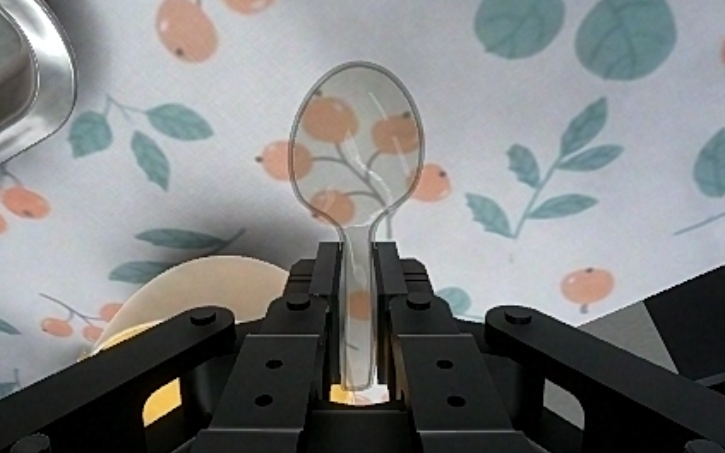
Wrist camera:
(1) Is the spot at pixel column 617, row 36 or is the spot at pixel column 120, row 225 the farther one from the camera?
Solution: The spot at pixel column 120, row 225.
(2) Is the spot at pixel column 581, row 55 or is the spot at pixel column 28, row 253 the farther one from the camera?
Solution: The spot at pixel column 28, row 253.
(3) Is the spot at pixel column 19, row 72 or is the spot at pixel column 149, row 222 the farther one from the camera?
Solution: The spot at pixel column 149, row 222.
